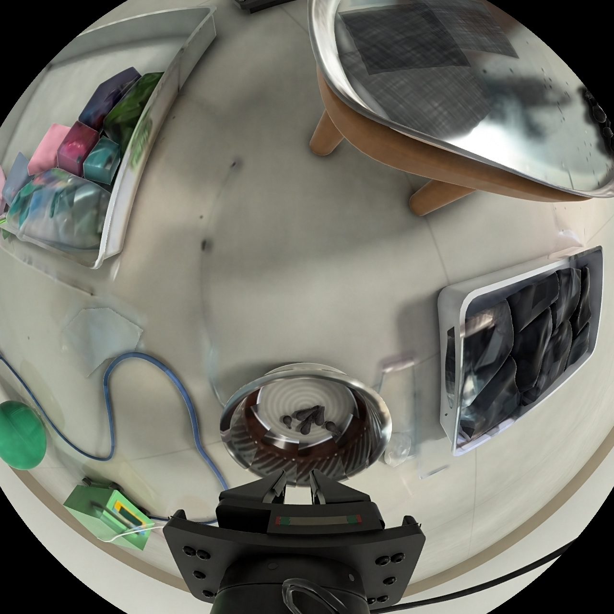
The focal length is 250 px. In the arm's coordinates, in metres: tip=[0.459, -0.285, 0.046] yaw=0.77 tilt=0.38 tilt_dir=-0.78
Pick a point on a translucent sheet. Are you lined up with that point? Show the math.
Translucent sheet: at (86, 346)
Where the gripper would land: (300, 391)
Gap right in the picture ≈ -0.320 m
Gap up in the picture ≈ 0.039 m
Picture right, in the arm's axes = (cos(yaw), sin(yaw)) = (cos(0.77), sin(0.77)) = (0.718, 0.696)
Picture up, in the arm's axes = (-sin(yaw), cos(yaw)) = (-0.696, 0.718)
Move = gap right · picture right + gap up · picture up = -0.320 · (0.718, 0.696) + 0.039 · (-0.696, 0.718) = (-0.257, -0.195) m
New position = tip + move = (0.459, -0.285) + (-0.257, -0.195) = (0.202, -0.480) m
Length of the move = √((-0.257)² + (-0.195)²) = 0.323 m
Lined up (within 0.02 m)? 0.323 ≥ 0.02, so no
